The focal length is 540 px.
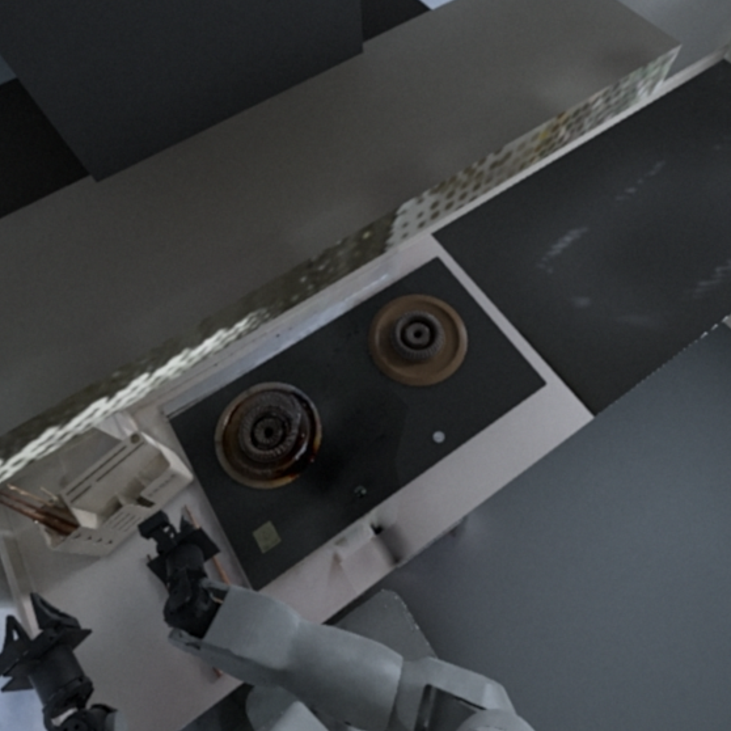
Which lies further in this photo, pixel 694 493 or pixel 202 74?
pixel 694 493

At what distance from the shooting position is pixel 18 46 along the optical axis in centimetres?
36.5

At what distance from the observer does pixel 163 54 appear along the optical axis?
1.394ft

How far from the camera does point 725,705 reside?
1697 mm

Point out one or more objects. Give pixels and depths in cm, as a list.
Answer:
- cream utensil holder (126, 489): 106.7 cm
- stained metal disc (304, 418): 117.7 cm

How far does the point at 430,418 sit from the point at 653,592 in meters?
1.196

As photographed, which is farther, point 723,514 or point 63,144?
point 723,514

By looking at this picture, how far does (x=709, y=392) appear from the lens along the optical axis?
203.4 cm

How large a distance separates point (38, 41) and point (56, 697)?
0.798 metres

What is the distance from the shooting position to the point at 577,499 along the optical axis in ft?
6.319

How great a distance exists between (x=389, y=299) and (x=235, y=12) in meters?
0.868

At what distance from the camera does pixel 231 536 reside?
1105 millimetres

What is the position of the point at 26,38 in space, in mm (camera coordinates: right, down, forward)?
(-241, -233, 364)

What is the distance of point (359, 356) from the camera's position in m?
1.222

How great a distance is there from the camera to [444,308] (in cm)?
124.6

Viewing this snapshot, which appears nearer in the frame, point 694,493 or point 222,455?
point 222,455

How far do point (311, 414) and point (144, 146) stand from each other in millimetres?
758

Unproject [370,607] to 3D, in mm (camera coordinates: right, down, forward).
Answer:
(14, 685, 1615)
